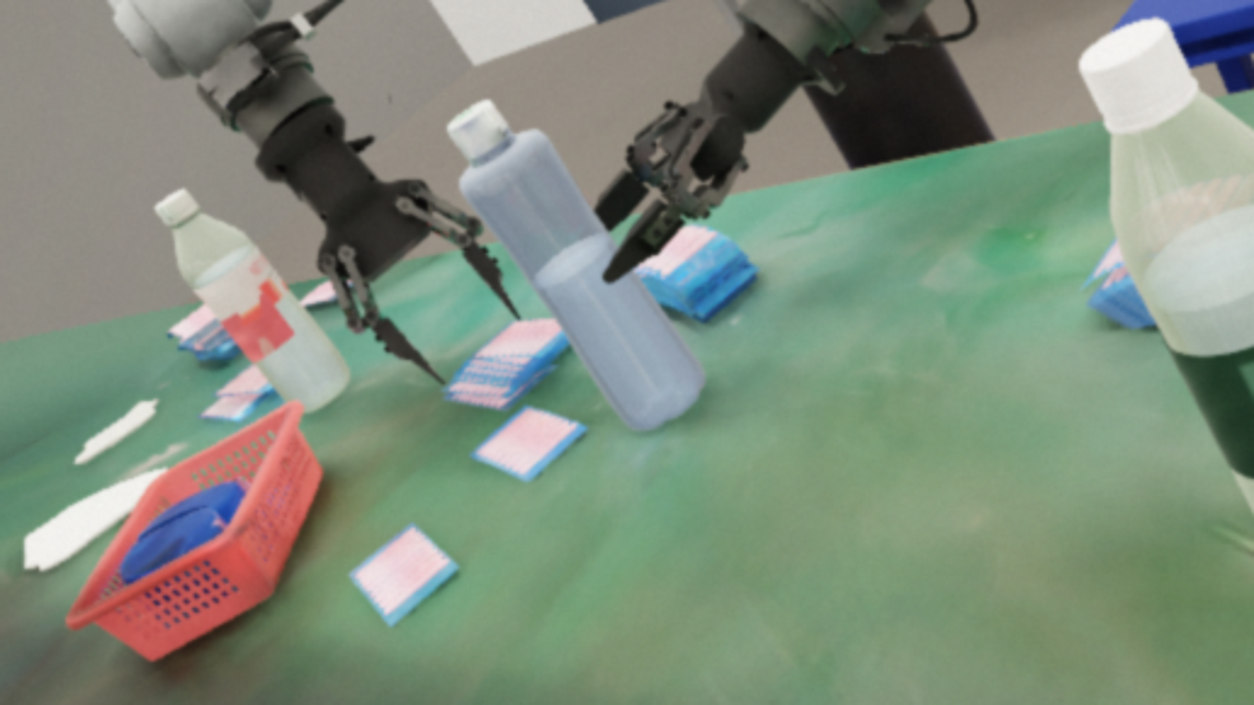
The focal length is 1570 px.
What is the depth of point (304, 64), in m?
1.085
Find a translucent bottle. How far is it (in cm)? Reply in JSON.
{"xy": [608, 329], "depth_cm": 97.8}
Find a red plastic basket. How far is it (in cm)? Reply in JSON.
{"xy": [222, 555], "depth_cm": 109.9}
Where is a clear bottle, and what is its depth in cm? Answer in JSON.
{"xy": [268, 329], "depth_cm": 139.4}
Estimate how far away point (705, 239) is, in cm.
114.0
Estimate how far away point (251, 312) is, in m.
1.385
